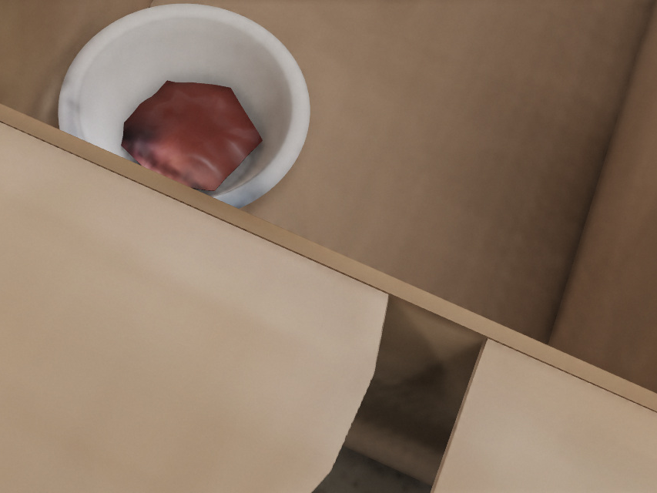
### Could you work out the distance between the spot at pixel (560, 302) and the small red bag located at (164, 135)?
About 25.8cm, straight-line.

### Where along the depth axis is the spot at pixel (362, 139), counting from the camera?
46.9cm, roughly.

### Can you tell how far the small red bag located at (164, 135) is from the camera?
Estimated at 43.4cm.

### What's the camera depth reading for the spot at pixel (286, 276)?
I'd say 15.3cm.

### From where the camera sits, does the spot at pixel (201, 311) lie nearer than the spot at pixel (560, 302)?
Yes

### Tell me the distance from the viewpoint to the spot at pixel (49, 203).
15.4cm from the camera.

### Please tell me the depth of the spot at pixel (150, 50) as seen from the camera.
Its depth is about 44.1cm.

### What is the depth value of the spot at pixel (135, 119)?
I'd estimate 44.3cm.

